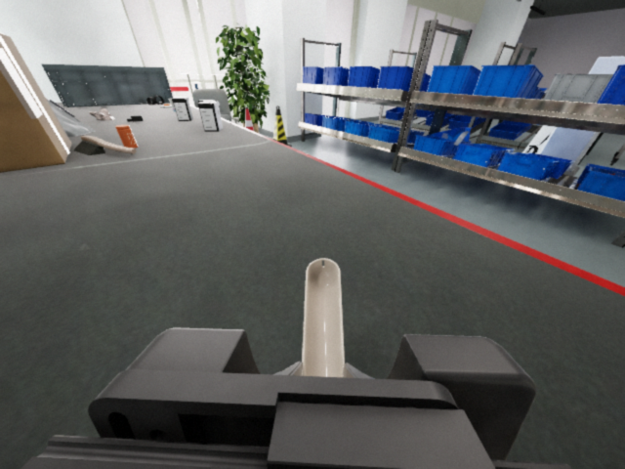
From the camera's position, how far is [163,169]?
71.6 cm

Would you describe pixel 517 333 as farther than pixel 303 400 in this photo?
Yes

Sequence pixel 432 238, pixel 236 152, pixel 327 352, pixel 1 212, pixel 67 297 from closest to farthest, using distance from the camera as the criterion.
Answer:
pixel 327 352 < pixel 67 297 < pixel 432 238 < pixel 1 212 < pixel 236 152

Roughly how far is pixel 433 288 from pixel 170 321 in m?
0.364

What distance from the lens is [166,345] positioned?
0.046 meters

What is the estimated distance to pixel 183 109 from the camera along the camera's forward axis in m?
1.379

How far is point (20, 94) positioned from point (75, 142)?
39.2 cm

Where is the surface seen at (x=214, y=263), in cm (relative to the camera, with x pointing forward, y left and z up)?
(37.0, 16.2, -4.8)

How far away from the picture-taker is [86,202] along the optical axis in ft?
1.736

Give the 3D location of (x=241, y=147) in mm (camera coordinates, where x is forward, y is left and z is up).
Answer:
(949, 300, 370)

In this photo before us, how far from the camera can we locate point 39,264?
0.361 meters

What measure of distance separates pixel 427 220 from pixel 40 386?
2.021ft

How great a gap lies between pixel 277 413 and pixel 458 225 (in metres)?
0.549

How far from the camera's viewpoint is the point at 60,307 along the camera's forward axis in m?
0.296

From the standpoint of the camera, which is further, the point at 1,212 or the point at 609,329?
the point at 1,212

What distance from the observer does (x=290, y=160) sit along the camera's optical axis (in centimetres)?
81.3

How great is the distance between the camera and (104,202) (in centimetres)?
53.1
